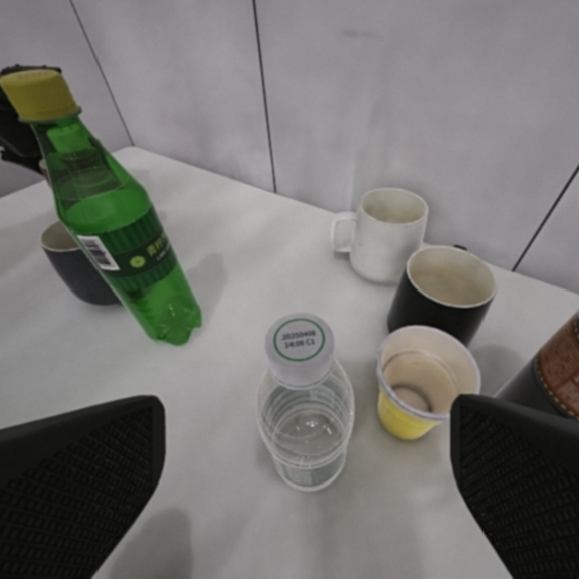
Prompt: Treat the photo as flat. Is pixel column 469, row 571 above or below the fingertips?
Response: Below.

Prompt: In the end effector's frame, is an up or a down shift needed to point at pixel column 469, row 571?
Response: Down.

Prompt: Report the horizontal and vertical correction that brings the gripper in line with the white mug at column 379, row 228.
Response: 6.8 cm right / 10.4 cm up.

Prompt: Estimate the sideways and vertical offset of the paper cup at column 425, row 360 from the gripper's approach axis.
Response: 9.3 cm right / 2.6 cm down.

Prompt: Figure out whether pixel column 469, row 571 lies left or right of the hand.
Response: Right.

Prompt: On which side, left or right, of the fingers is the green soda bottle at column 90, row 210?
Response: Left.

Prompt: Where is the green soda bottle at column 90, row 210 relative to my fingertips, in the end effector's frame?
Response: 15.3 cm left / 9.0 cm up / 12.7 cm forward.

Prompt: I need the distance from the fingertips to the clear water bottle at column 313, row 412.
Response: 7.0 cm.

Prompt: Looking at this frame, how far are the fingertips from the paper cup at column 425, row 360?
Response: 20.9 cm.

